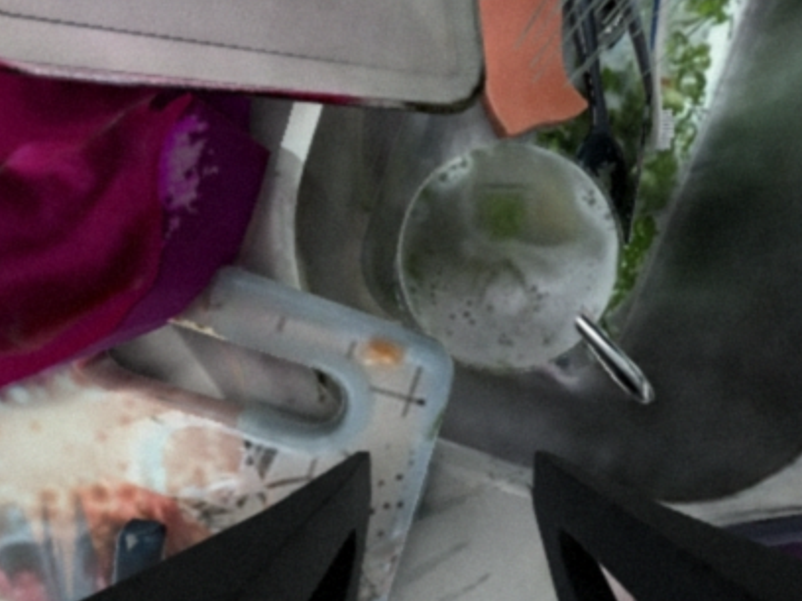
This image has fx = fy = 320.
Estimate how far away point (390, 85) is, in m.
0.095
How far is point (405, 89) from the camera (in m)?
0.097
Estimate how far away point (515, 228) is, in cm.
24.1
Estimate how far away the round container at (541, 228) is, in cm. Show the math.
Real span ≈ 17.7 cm
Opposite edges: (511, 137), (511, 370)
Span in the image = 370 − 137 = 233 px
Depth = focal length × real span / span in the image = 320 × 17.7 / 233 = 24.3 cm
